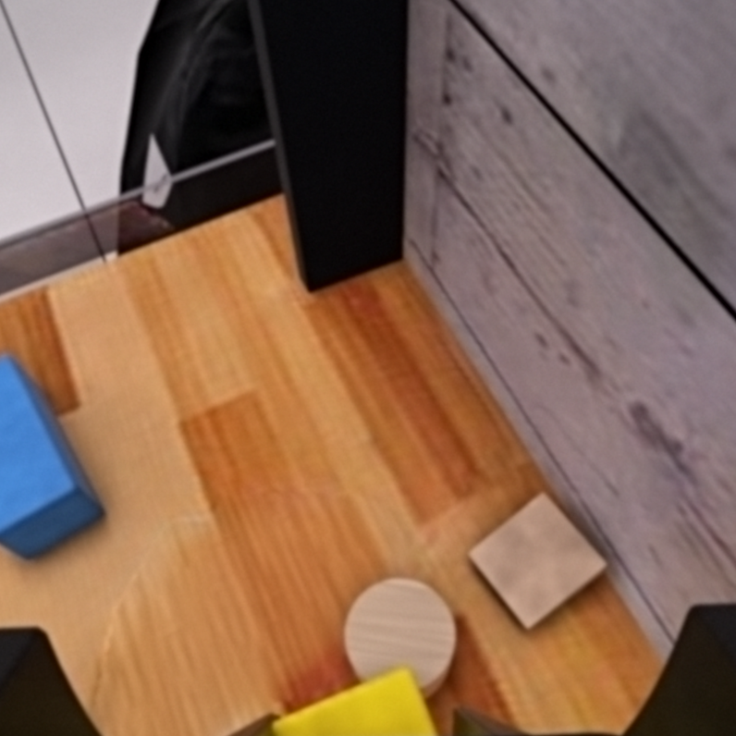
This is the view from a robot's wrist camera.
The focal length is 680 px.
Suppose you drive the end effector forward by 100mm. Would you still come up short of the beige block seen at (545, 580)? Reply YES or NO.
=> NO
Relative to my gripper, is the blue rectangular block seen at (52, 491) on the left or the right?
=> left
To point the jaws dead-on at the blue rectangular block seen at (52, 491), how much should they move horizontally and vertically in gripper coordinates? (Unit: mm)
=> 96mm left, 13mm up
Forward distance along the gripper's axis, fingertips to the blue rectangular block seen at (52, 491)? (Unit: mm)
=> ~81mm
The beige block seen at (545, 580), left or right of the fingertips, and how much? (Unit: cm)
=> 5.7cm right
